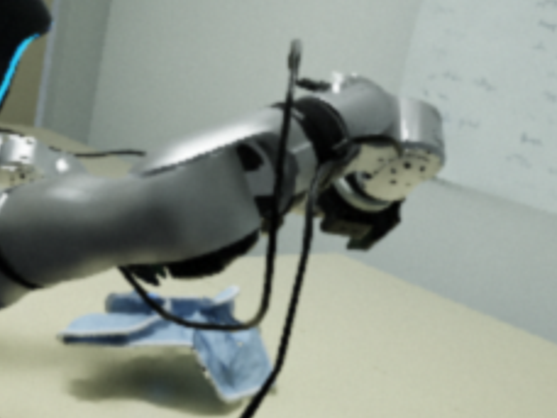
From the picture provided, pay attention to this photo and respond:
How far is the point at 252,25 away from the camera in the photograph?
275.8cm

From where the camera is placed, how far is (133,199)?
1.324 ft

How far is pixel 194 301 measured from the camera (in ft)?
3.33

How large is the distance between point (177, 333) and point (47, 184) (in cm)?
51.9

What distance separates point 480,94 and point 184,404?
4.859 ft

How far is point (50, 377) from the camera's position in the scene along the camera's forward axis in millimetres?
958

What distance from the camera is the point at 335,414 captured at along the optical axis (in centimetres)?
101.3

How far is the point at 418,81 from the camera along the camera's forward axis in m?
2.26

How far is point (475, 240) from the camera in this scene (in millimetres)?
2120

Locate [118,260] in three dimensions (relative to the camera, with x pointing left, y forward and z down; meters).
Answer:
(0.090, 0.427, 0.030)

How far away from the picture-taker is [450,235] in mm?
2177

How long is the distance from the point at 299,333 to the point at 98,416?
1.620 feet

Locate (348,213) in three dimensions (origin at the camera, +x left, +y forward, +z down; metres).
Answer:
(-0.056, 0.587, 0.004)

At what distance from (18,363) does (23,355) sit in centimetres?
2.4

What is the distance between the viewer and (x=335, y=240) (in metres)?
2.48

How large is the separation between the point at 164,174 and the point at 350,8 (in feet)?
7.12

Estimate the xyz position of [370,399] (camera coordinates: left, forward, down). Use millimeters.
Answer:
(-138, 1085, 287)
